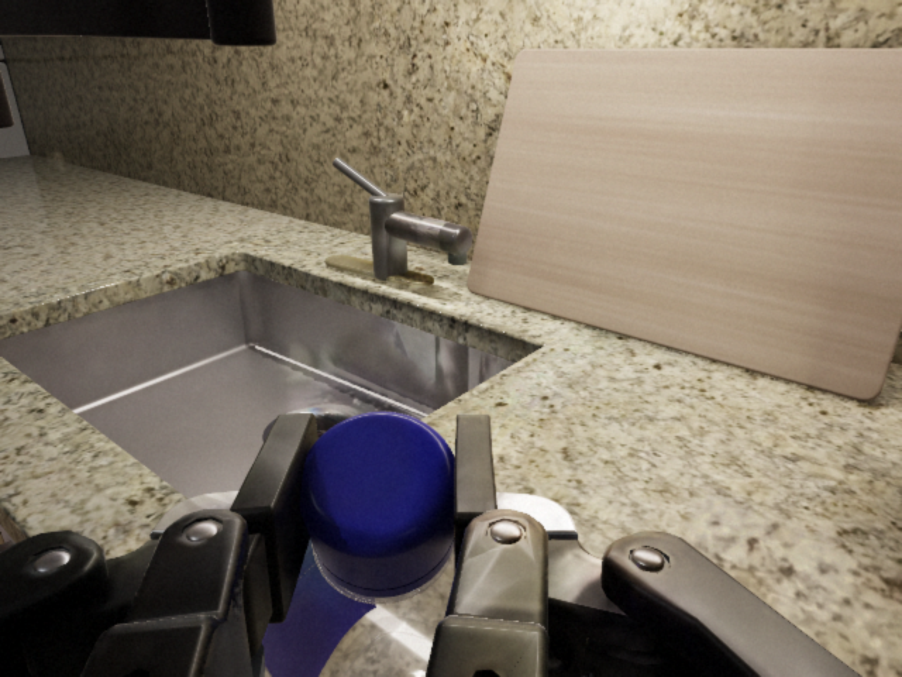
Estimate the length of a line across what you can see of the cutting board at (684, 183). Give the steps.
Physical span ≈ 31.0 cm
Endpoints: (684, 47), (684, 352)
Apparent span = 352 − 47 = 305 px
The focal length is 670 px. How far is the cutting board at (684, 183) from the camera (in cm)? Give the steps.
Distance = focal length × physical span ÷ apparent span = 670 × 31.0 ÷ 305 = 68.1 cm
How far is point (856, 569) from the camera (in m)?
0.406
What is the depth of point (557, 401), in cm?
59.7
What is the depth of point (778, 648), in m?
0.073
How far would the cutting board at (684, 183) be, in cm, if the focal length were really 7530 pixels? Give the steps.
Distance = focal length × physical span ÷ apparent span = 7530 × 31.0 ÷ 305 = 765.3 cm
